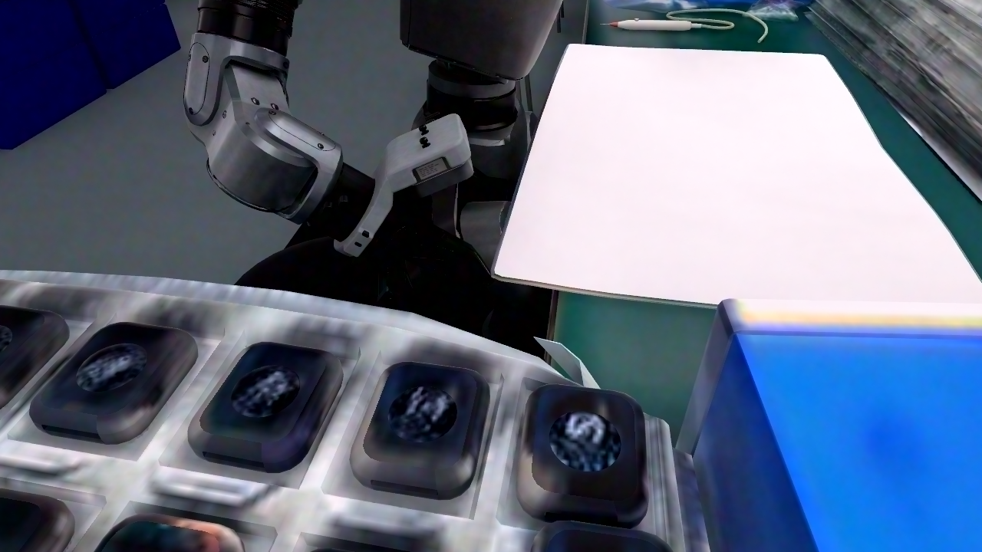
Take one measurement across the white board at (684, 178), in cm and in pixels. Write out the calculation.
True size ~ 30.9 cm
Opposite edges: (520, 171), (915, 188)
Apparent size = sqrt((915 - 520)**2 + (188 - 171)**2) = 395 px
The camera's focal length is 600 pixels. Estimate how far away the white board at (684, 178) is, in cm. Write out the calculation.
Depth = focal length * true size / apparent size = 600 * 30.9 / 395 = 46.9 cm
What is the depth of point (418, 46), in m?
0.501
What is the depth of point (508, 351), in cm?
25.4
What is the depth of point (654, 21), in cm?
79.9
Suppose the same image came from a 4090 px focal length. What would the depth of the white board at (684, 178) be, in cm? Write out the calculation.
Depth = focal length * true size / apparent size = 4090 * 30.9 / 395 = 320.0 cm
